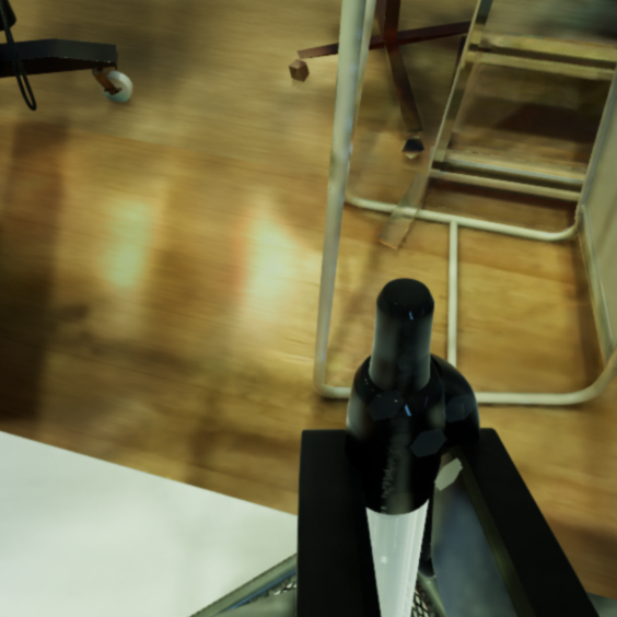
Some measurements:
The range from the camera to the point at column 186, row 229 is 1.30 m.
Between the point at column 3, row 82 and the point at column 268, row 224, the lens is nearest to the point at column 268, row 224.
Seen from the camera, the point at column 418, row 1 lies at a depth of 1.74 m.
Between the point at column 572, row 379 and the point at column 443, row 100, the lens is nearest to the point at column 572, row 379.
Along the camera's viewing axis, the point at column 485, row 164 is 1.37 m out.
